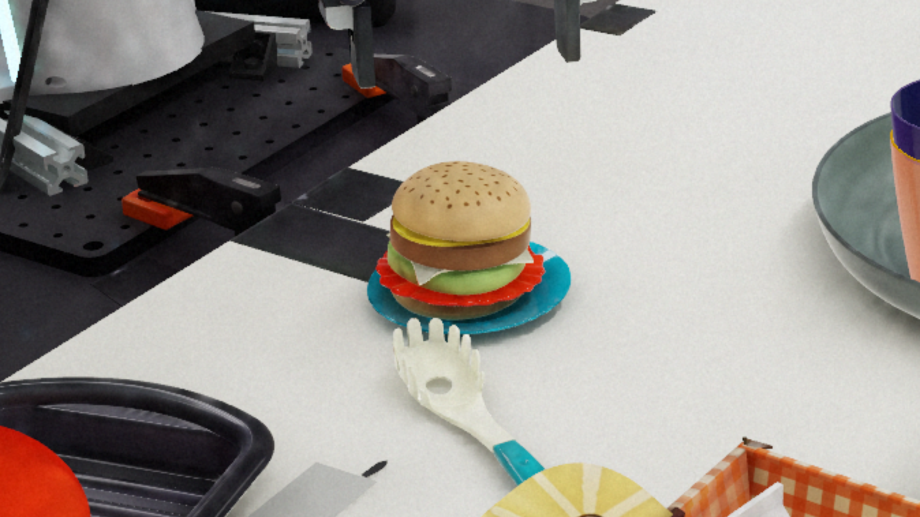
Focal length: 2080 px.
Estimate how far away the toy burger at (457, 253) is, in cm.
100.7
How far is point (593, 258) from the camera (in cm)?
106.0
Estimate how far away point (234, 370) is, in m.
0.961
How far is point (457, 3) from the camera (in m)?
1.508
